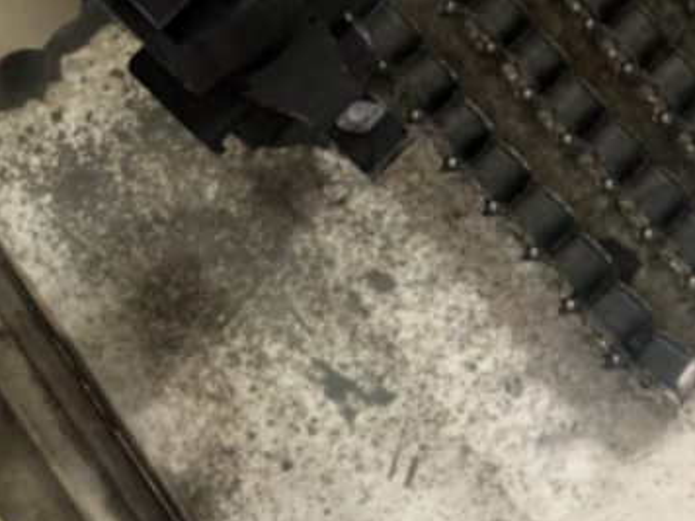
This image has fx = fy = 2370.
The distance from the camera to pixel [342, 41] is 1.030 meters.
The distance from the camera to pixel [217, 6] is 0.976 meters.
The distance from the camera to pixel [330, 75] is 0.998 meters.
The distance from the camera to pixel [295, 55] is 1.009 meters.
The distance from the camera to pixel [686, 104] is 1.096 meters.
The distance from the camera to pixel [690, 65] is 1.092 meters.
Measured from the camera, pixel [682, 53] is 1.094 meters away.
